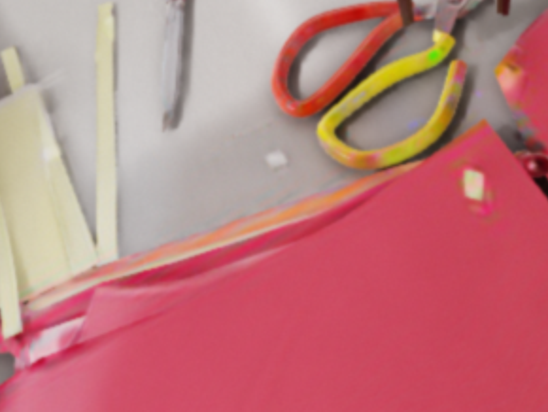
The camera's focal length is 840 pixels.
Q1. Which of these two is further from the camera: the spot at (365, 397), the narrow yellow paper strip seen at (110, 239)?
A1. the narrow yellow paper strip seen at (110, 239)

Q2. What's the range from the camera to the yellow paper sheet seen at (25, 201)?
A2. 560 mm

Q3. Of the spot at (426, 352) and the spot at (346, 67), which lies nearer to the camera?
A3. the spot at (426, 352)

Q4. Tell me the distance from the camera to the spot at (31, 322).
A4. 512 mm

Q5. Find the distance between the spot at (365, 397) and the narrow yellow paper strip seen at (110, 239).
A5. 190 mm

